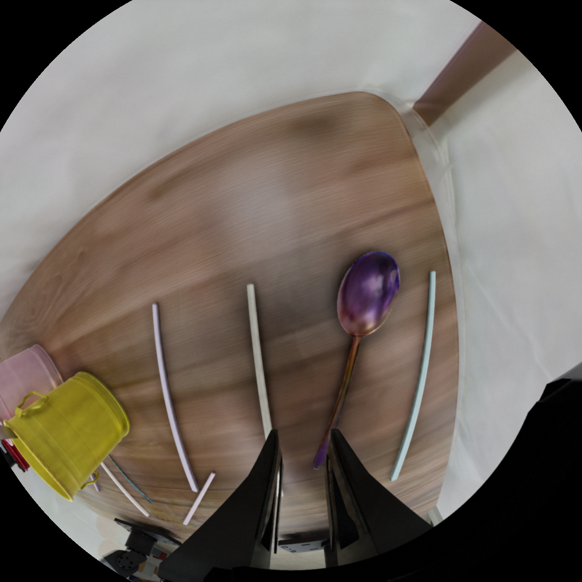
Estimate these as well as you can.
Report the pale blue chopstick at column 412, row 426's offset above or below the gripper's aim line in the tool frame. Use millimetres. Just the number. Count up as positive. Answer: -72
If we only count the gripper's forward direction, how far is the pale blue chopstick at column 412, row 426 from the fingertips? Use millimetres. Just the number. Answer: 48
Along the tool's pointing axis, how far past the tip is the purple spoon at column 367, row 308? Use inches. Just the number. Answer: 2.7
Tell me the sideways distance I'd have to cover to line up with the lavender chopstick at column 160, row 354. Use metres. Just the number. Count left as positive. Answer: +0.104
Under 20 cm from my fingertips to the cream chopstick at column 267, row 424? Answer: yes
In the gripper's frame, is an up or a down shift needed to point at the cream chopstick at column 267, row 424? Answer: down
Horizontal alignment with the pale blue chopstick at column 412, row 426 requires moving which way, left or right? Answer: right
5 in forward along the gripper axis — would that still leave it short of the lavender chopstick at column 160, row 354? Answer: no
